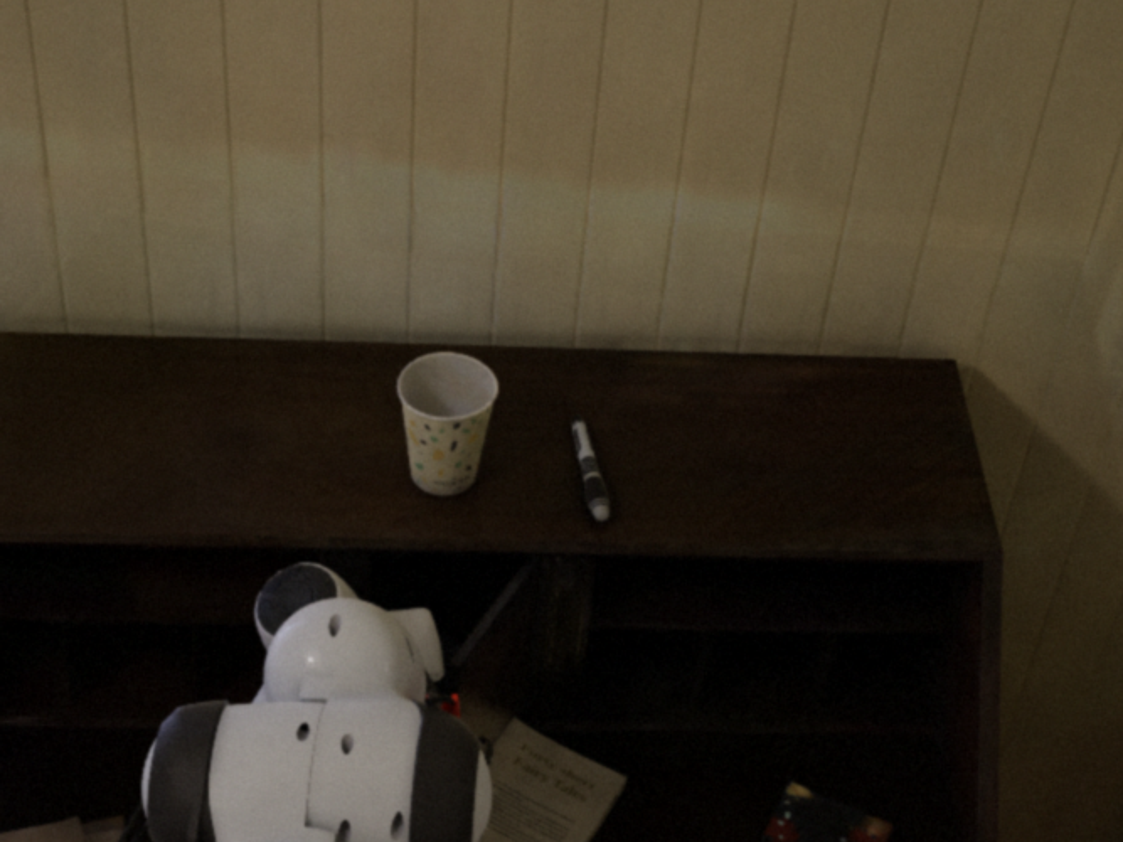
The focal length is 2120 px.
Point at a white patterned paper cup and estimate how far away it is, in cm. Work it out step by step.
Location: (460, 393)
Opposite edges: (447, 351), (447, 495)
Apparent span = 495 − 351 = 144 px
Real span ≈ 13.2 cm
Depth = focal length × real span / apparent span = 2120 × 13.2 / 144 = 194.3 cm
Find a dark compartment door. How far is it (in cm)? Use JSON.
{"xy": [505, 642], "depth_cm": 193.9}
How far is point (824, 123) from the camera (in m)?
1.969
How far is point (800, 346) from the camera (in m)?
2.162
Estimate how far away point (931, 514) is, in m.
1.989
